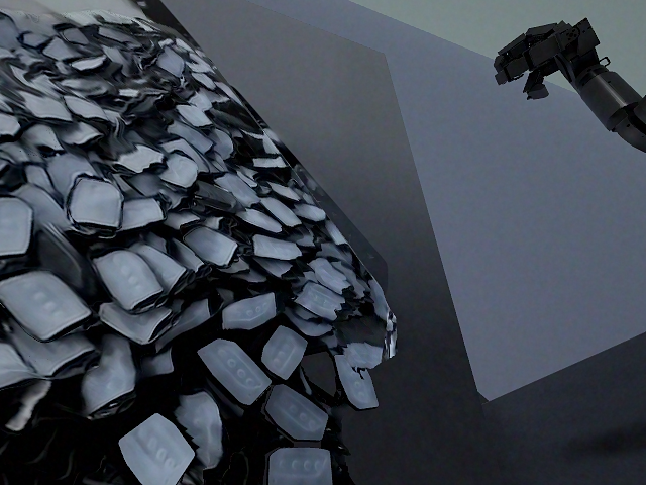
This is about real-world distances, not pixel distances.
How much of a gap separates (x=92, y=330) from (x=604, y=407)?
457 mm

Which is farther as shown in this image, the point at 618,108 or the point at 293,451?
the point at 618,108

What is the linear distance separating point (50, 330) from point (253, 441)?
0.160 metres

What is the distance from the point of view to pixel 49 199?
0.243 meters

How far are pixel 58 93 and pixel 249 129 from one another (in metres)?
0.221

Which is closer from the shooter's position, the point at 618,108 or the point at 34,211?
the point at 34,211

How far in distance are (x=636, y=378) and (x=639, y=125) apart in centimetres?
33.7

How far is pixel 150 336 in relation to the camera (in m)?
0.230

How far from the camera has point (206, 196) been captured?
0.314m

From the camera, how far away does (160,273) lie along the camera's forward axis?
247 millimetres

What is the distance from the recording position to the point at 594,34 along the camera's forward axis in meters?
0.480

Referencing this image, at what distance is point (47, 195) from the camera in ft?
0.801

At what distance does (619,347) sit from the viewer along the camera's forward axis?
34.4 cm

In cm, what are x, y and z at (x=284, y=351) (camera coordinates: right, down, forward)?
(-3.6, 10.0, 28.3)

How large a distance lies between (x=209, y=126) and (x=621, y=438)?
0.543m

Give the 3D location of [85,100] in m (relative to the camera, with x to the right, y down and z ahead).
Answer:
(-0.270, -0.161, 0.349)

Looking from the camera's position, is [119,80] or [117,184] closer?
[117,184]

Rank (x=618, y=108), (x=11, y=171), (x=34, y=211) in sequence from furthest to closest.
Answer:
(x=618, y=108)
(x=11, y=171)
(x=34, y=211)

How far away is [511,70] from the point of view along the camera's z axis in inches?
22.23

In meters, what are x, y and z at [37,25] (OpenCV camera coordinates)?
(-0.473, -0.359, 0.509)

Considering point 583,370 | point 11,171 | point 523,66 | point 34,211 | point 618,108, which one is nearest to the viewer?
point 34,211

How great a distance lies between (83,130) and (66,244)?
0.503 feet

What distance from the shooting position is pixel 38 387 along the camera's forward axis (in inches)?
7.63
